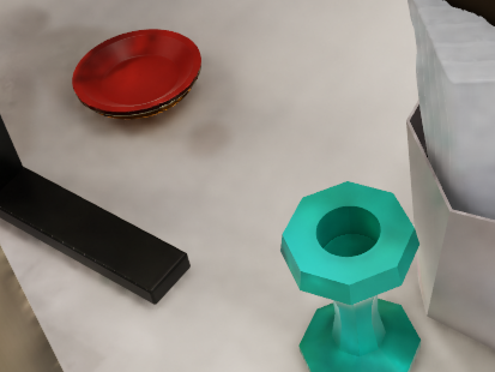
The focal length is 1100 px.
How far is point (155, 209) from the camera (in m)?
1.40
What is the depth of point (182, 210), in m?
1.39
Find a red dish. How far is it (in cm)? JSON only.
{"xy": [118, 60], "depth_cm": 154.3}
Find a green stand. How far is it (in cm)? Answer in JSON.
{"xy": [372, 354], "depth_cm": 120.8}
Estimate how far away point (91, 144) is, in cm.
147.3
